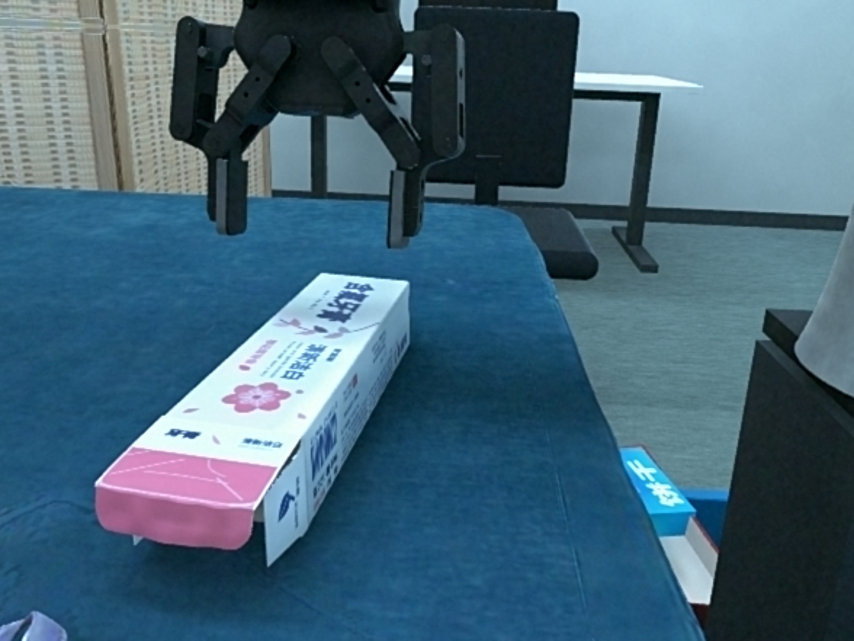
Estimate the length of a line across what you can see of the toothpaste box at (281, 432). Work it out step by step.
Actual size ≈ 7.1 cm
Endpoints: (220, 366), (331, 486)
Size in the image = √((331 − 220)² + (486 − 366)²) = 163 px
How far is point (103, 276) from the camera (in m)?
0.563
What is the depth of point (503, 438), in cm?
35.7
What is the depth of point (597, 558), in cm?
27.6
